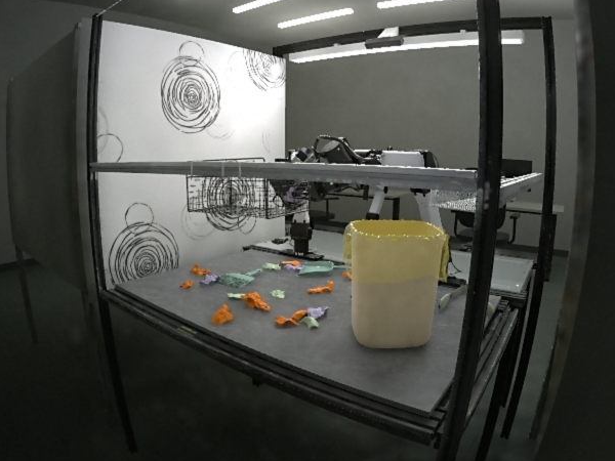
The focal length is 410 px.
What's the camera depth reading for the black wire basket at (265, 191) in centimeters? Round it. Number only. 80
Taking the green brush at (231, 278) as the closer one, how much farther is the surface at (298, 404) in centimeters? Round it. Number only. 49
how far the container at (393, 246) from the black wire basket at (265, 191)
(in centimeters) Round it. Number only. 28
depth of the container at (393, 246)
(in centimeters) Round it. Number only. 83
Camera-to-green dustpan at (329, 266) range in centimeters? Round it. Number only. 156
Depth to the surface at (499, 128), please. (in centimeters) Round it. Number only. 49
